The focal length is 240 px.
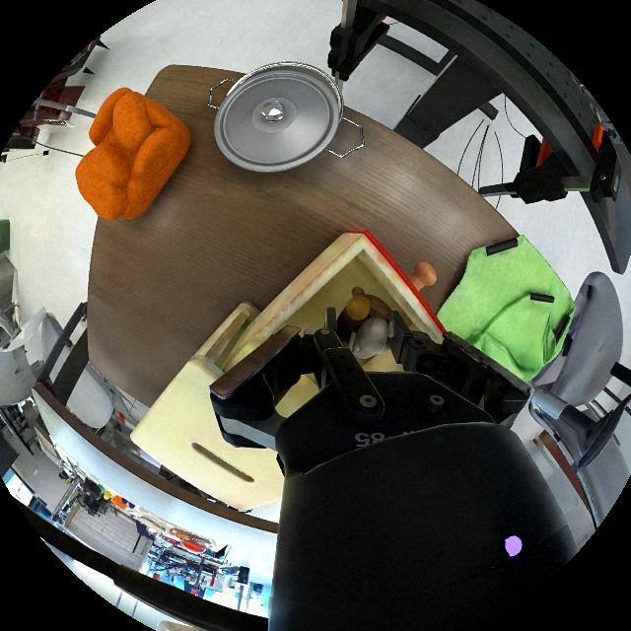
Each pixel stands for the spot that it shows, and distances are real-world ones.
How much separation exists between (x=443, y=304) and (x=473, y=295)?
0.035m

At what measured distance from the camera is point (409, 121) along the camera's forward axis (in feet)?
1.127

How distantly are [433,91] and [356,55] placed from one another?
0.530ft

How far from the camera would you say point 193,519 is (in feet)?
0.647

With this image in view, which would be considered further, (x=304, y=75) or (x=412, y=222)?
(x=412, y=222)

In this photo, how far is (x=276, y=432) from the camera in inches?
2.94

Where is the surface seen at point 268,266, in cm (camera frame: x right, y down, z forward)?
(-4.3, -4.5, 21.8)

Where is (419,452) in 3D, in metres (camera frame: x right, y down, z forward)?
(0.019, 0.025, 0.037)

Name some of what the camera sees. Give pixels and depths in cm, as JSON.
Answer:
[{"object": "silver pot", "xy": [308, 70], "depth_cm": 12.7}, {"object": "silver lid", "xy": [278, 119], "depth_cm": 13.8}]

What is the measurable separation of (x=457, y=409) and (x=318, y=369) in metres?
0.073

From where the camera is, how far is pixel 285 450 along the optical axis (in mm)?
65

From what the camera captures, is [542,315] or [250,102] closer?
[250,102]

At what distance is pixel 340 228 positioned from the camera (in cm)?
20.4

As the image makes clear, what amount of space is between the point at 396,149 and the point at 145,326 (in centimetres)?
33.0

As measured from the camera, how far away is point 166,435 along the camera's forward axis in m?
0.157

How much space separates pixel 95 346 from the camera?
26.2 centimetres

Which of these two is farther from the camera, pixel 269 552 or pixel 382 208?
pixel 269 552

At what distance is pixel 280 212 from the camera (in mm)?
200
